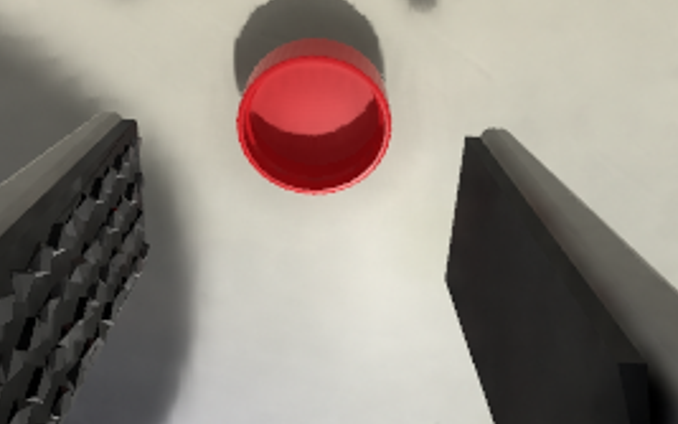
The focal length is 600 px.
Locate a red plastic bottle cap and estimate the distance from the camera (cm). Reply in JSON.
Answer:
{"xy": [316, 112], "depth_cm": 12.5}

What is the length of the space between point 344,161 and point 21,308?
0.085 m

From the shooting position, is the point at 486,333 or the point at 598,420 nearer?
the point at 598,420

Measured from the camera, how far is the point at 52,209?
59 mm

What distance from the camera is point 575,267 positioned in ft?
0.183

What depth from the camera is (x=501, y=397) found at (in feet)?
0.227

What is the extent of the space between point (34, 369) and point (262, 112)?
0.078 meters

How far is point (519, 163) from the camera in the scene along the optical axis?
0.076m

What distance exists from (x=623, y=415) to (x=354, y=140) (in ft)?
0.298

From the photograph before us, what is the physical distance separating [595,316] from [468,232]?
0.036 m

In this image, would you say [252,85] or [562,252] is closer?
[562,252]

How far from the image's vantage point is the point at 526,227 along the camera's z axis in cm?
6.2

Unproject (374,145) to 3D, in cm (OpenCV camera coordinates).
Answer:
(0.7, -1.4, 12.2)

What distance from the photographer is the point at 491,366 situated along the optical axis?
0.240 feet

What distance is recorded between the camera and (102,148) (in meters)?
0.074

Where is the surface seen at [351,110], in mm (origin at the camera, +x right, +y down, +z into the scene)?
(2, -22, 125)

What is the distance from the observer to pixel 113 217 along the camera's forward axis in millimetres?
76
